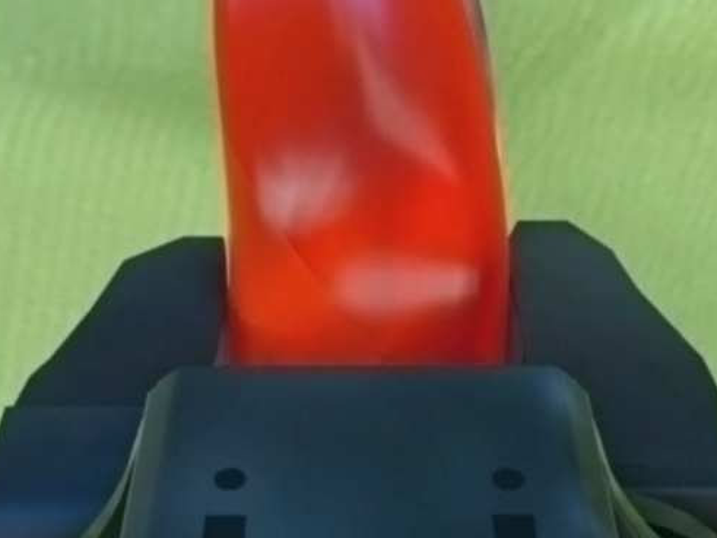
what's the real distance the spot at (57, 193) to the spot at (124, 247)
[cm] Answer in JSON. Answer: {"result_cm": 1.2}
Given the spot at (35, 502) and the spot at (37, 236), return the one farther from the camera. Answer in JSON. Answer: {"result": "spot at (37, 236)"}
Of the two, the spot at (484, 389) and the spot at (8, 141), which one is farther back? Answer in JSON. Answer: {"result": "spot at (8, 141)"}
Work out how far the spot at (37, 236) is from the spot at (35, 502). [cm] Answer in JSON. Answer: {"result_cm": 9.9}
Please give distance of the spot at (484, 389) from the spot at (377, 383). [cm] Answer in JSON. Answer: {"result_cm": 0.7}
Depth to the spot at (57, 193), please. [cm] Answer in JSON. Answer: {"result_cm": 21.5}
If I'm looking through this camera, how far away is the spot at (377, 383) (cm)? Answer in JSON. Answer: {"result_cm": 10.0}
